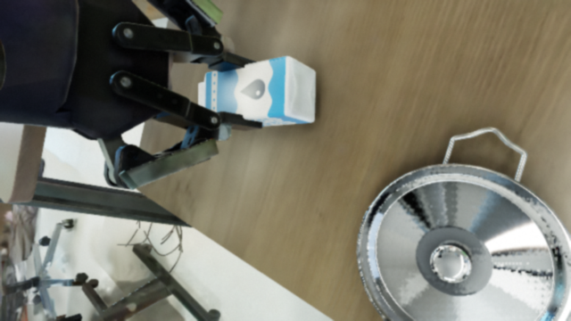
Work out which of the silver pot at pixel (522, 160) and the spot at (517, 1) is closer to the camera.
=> the silver pot at pixel (522, 160)
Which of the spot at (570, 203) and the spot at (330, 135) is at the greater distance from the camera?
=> the spot at (330, 135)
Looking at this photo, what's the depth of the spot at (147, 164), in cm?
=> 17.2 cm
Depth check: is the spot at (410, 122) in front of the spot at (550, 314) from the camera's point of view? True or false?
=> false
